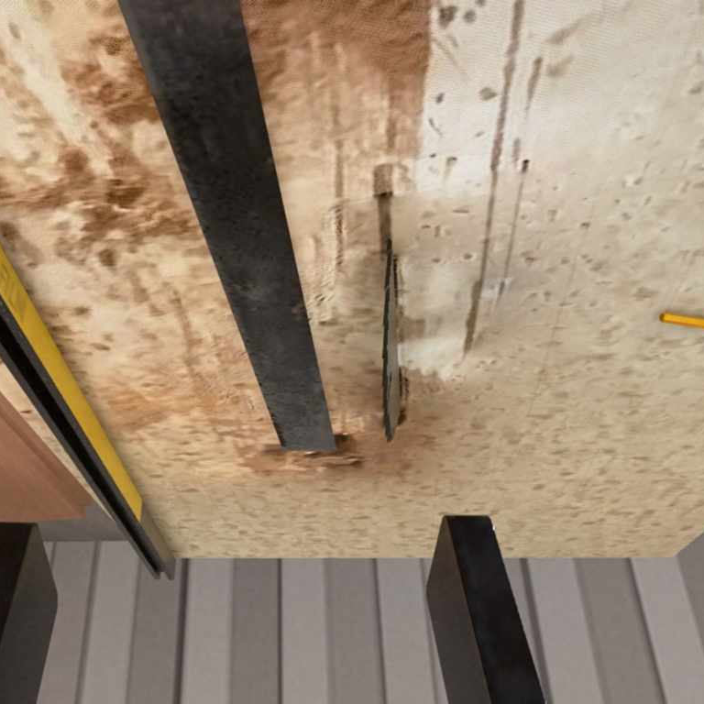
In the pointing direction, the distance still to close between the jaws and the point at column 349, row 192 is thirty-two centimetres.
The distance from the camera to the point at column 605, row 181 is forty-three centimetres.
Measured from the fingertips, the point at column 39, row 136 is thirty-four centimetres away.
